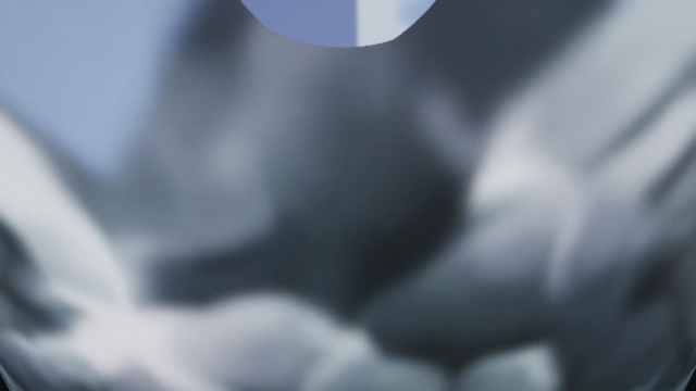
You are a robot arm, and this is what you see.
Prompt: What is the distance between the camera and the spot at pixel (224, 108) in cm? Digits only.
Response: 1.9

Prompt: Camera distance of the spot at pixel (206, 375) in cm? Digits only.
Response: 2.6

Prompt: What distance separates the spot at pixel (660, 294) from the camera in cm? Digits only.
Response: 2.8

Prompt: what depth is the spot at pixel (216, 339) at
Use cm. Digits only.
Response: 2.5

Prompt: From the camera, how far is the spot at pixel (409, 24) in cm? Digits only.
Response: 9.1

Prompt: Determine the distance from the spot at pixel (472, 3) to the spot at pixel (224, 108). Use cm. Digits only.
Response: 0.9

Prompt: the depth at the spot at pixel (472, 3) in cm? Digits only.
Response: 1.7

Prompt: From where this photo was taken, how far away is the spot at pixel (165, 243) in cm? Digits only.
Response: 2.2

